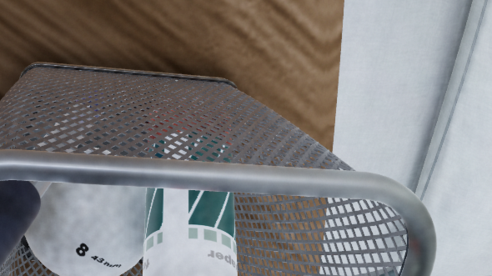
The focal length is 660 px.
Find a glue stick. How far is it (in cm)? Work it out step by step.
Position in the image: (174, 273)
Opposite edges: (142, 265), (236, 265)
Span in the image = 236 - 142 = 94 px
Actual span ≈ 2.6 cm
Distance from the camera = focal length * actual span / span in the image = 660 * 2.6 / 94 = 18.3 cm
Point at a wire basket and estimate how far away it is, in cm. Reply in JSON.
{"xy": [122, 97], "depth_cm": 17.1}
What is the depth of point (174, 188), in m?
0.113
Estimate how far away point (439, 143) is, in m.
0.632
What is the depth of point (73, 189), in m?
0.192
